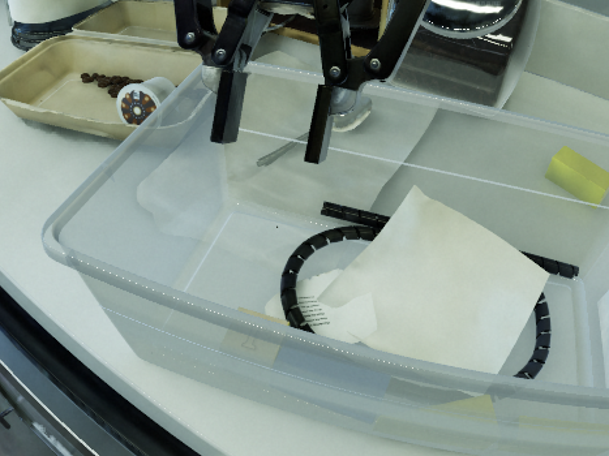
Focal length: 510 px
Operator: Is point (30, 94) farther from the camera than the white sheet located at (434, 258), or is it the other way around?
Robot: Point (30, 94).
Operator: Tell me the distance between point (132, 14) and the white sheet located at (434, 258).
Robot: 0.539m.
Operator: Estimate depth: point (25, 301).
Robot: 0.327m.
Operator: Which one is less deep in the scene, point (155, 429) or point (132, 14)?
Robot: Point (155, 429).
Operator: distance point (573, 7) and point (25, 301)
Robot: 0.665m.
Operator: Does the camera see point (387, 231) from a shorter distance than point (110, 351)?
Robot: No.
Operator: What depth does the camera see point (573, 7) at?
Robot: 0.534m.
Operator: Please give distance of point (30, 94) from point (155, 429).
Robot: 0.383m.
